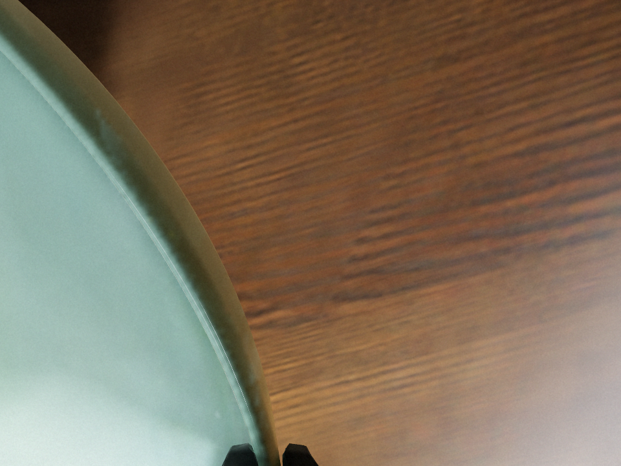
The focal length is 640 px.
> Give me the direct distance from the spot at pixel column 249, row 456 to the spot at pixel column 563, row 411.
A) 28.8 centimeters
B) 8.2 centimeters
C) 15.4 centimeters
C
> Determine whether the spot at pixel column 528, row 380 is located at a distance greater than 10 centimeters from the camera.
A) Yes
B) No
A
> Compute the depth of the spot at pixel column 544, row 417 in camera coordinates.
A) 11.7 centimeters
B) 20.9 centimeters
B
> Between the spot at pixel column 249, row 456 and the spot at pixel column 563, row 411, which is at greater depth?
A) the spot at pixel column 249, row 456
B) the spot at pixel column 563, row 411
B
> Of the spot at pixel column 251, row 380 and the spot at pixel column 308, row 172, which has the smaller depth?
A) the spot at pixel column 308, row 172
B) the spot at pixel column 251, row 380
B
> From the viewpoint of this shot, is the spot at pixel column 515, row 153 under 8 centimeters away?
A) No
B) Yes
A
> How far would I have to move to get from the spot at pixel column 544, row 417 to the spot at pixel column 528, row 380 in a straight line?
1.4 centimeters
